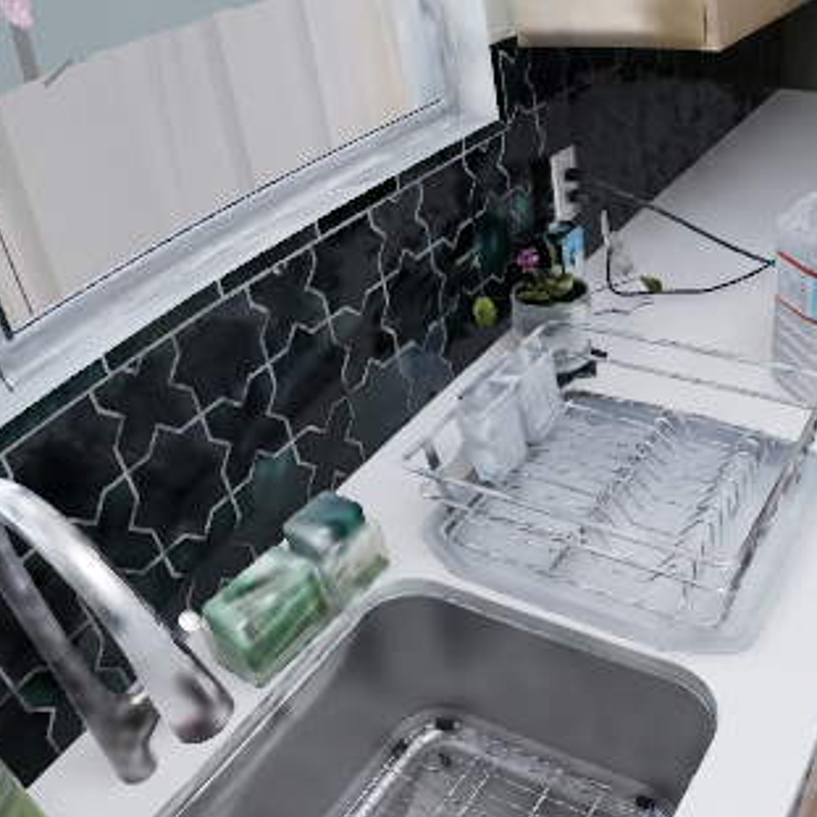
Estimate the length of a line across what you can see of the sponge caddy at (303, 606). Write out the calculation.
True size ~ 22.0 cm
Edge pixels: (215, 659), (388, 557)
Size in pixels = sqrt((388 - 215)**2 + (659 - 557)**2) = 201 px
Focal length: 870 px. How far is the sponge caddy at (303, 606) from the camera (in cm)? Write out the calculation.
Depth = focal length * true size / size in pixels = 870 * 22.0 / 201 = 95.2 cm
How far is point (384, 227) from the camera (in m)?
1.056
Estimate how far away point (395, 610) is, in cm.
97.0
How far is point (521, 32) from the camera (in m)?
1.189
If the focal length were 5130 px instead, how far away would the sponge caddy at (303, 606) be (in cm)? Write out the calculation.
Depth = focal length * true size / size in pixels = 5130 * 22.0 / 201 = 561.5 cm
